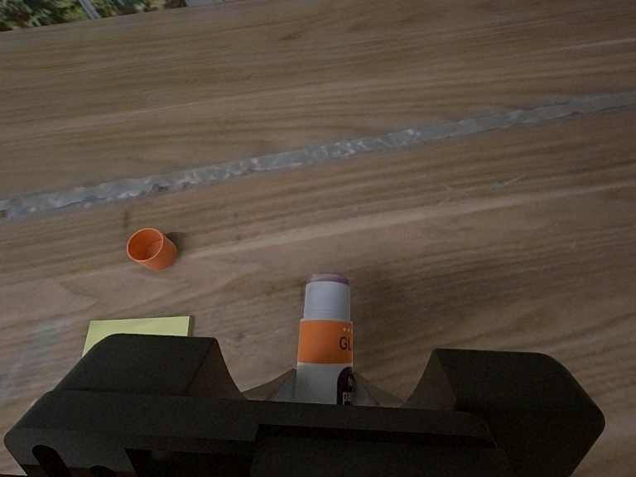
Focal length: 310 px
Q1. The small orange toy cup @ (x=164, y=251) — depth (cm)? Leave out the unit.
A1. 23.6

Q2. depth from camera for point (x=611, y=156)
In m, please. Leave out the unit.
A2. 0.284

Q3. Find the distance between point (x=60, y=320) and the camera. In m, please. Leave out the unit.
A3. 0.237

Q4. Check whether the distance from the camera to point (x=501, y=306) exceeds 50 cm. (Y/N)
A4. N.

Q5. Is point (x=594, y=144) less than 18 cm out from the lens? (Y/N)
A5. N.

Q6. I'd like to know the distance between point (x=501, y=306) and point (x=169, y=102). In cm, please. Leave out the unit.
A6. 36.9

